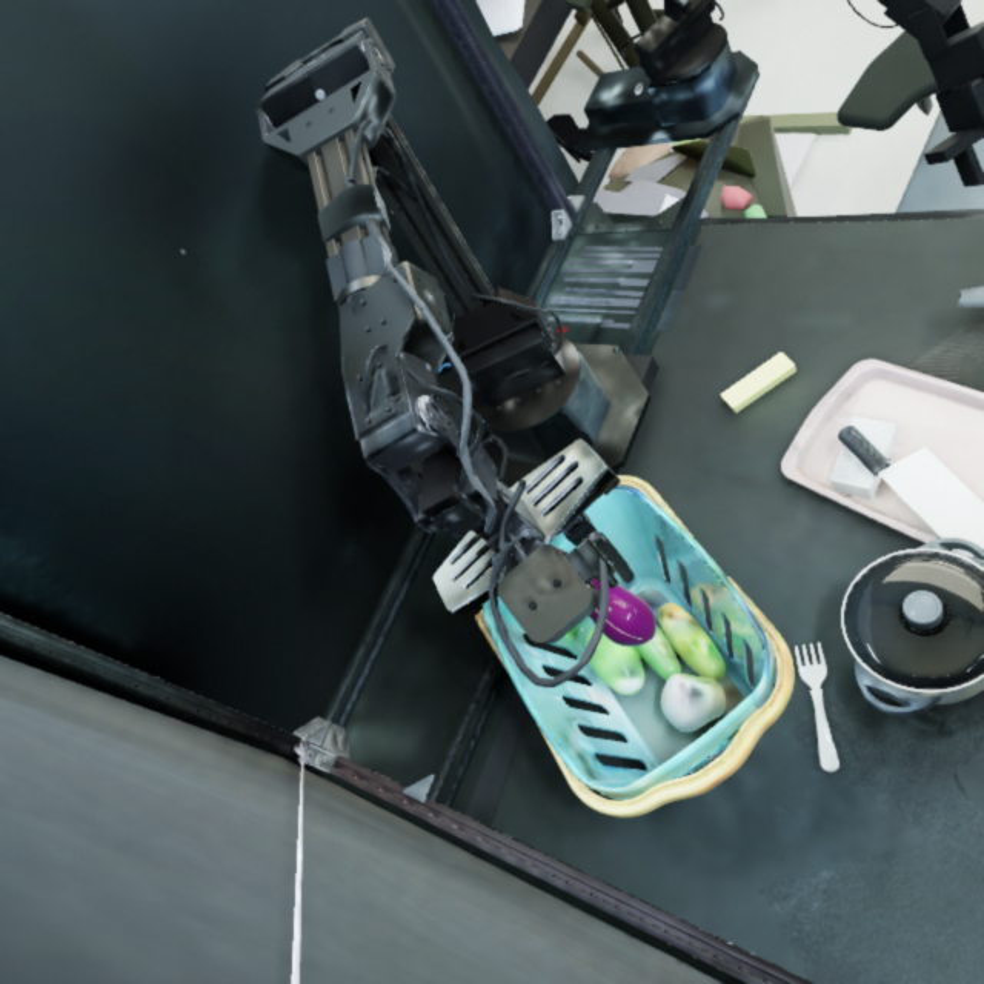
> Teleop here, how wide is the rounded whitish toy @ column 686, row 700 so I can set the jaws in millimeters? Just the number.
53
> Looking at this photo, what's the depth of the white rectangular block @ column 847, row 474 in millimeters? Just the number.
748
